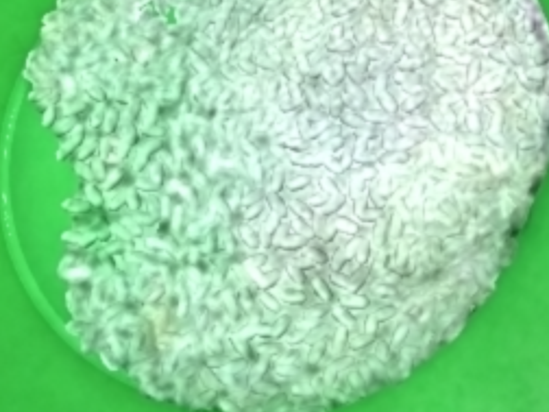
Query: Let me know the depth of the rice @ (373, 86). Use meters.
Result: 0.21 metres
Query: Where along the depth axis is point (49, 1), counting from the camera? Use meters.
Result: 0.23 metres
Query: Find the distance between point (386, 55) and the camera. Use meters.
Result: 0.21 metres
